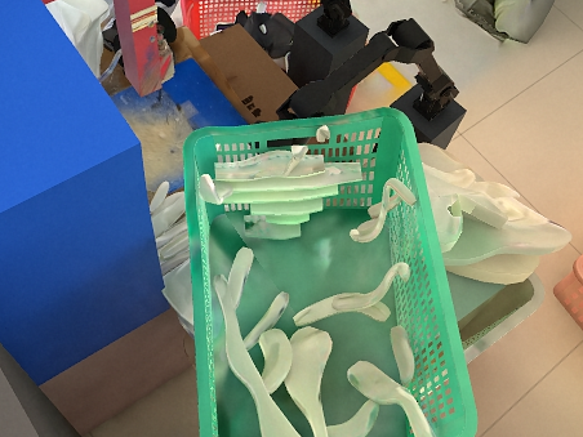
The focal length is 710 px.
Camera distance of the green plastic basket near (275, 304)?
A. 1.28 meters B. 0.70 meters C. 2.36 meters D. 4.34 meters

A

From the camera's viewpoint, is the spot at (524, 36) closer in than the spot at (302, 282)?
A. Yes B. No

B

Report the depth value at the spot at (360, 355).
A. 2.20 meters B. 1.30 meters

B

What is the distance between the camera and the spot at (366, 348)?
A. 0.78 meters B. 1.31 meters

B

The spot at (174, 239) vs the spot at (265, 374), which is nearer the lens?
A. the spot at (265, 374) B. the spot at (174, 239)

A

How far is the spot at (302, 282) located from the green plastic basket near (275, 304)?
A. 0.10 meters B. 0.15 meters

A

